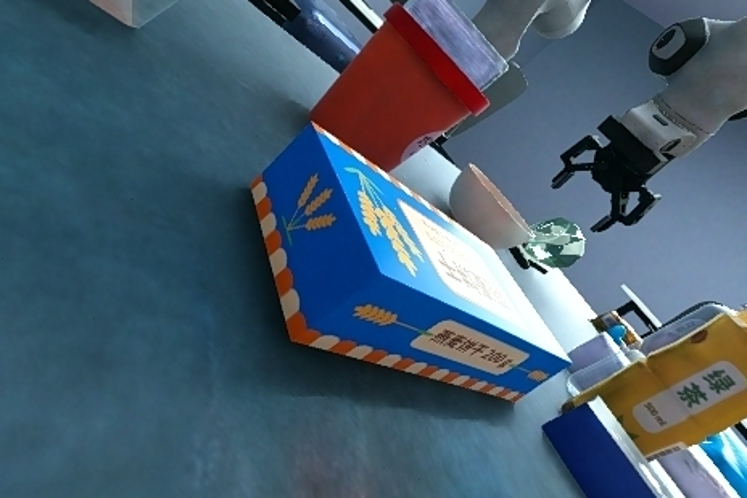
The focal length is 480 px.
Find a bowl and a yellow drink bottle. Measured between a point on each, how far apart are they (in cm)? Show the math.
Bowl: at (470, 208), depth ≈ 56.4 cm
Yellow drink bottle: at (678, 406), depth ≈ 33.6 cm
Gap in the image plane ≈ 14.7 cm
Depth gap = 56.4 − 33.6 = 22.8 cm
Total distance = √(gap in the image plane² + depth gap²) = √(14.7² + 22.8²) = 27.1 cm
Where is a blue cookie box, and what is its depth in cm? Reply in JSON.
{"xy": [379, 305], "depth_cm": 18.6}
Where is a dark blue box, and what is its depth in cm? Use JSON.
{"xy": [602, 460], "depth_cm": 30.5}
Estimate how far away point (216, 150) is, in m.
0.252
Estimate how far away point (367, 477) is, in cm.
16.9
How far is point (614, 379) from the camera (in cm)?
36.6
